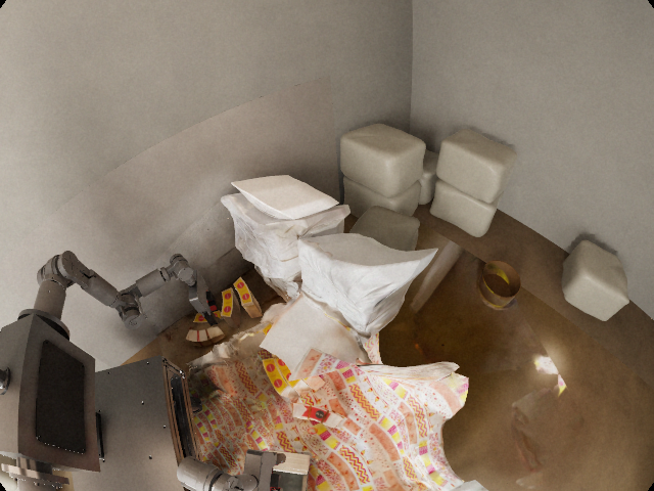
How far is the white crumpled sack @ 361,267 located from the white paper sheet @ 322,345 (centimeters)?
34.7 centimeters.
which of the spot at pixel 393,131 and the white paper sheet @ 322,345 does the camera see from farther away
The spot at pixel 393,131.
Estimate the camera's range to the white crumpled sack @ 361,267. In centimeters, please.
96.1 centimeters.
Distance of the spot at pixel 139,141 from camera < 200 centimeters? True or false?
True.
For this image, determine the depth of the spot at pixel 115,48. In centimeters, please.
55.6 centimeters.
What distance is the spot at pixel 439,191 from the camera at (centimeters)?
157.2 centimeters.
